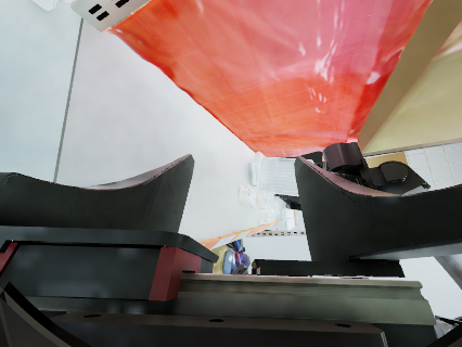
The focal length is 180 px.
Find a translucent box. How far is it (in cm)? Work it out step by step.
Position in the image: (247, 195)
Opposite edges: (247, 183), (247, 207)
Apparent span = 207 − 183 = 24 px
Actual span ≈ 7.5 cm
Distance from the camera = focal length × actual span / apparent span = 180 × 7.5 / 24 = 56.2 cm
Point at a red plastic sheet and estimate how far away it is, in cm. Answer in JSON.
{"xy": [393, 40], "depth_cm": 21.3}
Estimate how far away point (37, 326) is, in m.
0.010
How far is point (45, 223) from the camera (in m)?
0.045
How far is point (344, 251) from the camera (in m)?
0.080
